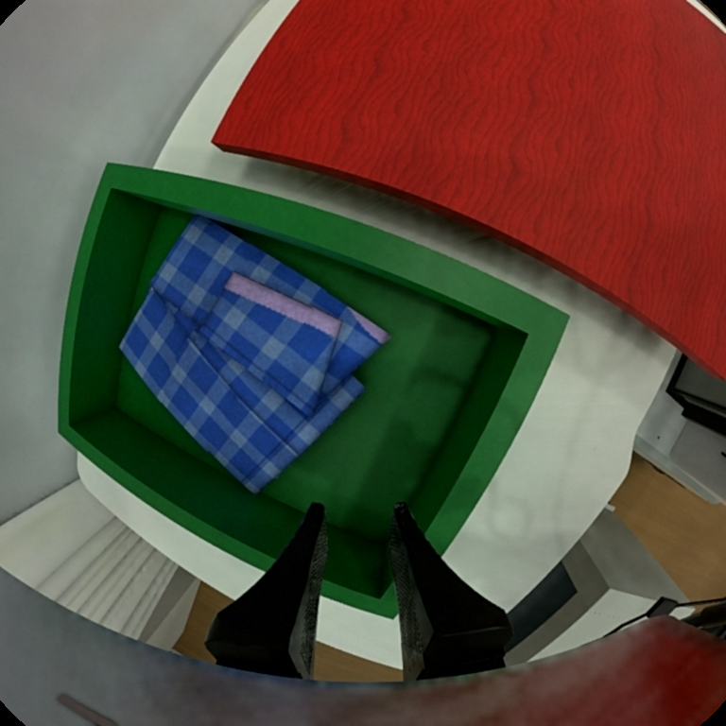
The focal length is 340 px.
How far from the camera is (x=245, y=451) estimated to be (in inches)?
11.35

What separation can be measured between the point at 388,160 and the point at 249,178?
0.15 metres

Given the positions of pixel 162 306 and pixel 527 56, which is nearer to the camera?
pixel 527 56

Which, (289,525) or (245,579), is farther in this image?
(245,579)

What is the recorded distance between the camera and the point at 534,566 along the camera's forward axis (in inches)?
11.67

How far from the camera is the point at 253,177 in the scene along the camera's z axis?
269 mm

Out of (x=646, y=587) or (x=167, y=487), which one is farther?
(x=646, y=587)

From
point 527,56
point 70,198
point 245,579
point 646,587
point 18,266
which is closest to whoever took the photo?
point 527,56

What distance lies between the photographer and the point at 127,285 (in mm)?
280

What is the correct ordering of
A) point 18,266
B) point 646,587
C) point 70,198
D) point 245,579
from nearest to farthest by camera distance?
point 18,266 → point 70,198 → point 245,579 → point 646,587

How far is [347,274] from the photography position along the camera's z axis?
0.27 metres

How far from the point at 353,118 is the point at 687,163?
26.5 cm

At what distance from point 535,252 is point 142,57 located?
0.39m

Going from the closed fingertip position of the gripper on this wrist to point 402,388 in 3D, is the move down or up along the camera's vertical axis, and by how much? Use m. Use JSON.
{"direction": "up", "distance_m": 0.043}

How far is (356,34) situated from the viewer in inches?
6.58

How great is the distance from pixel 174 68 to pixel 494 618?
0.46 m

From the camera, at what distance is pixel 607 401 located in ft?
0.85

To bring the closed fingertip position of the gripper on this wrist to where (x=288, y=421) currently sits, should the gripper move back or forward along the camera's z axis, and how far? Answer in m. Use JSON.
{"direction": "forward", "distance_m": 0.139}

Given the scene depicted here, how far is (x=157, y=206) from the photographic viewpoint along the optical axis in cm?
27.2

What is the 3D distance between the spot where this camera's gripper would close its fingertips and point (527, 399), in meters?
0.13

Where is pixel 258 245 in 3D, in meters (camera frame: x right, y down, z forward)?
(-0.090, -0.102, 0.274)

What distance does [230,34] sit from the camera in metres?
0.24

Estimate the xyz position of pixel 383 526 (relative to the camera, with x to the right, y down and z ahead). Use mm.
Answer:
(20, 156, 302)

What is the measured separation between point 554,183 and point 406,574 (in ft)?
0.74

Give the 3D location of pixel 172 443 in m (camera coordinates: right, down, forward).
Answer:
(-0.203, 0.086, 0.319)

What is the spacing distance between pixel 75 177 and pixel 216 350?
0.753 ft

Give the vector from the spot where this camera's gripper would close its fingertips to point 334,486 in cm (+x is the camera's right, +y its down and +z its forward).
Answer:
(-2.6, 5.1, 17.0)
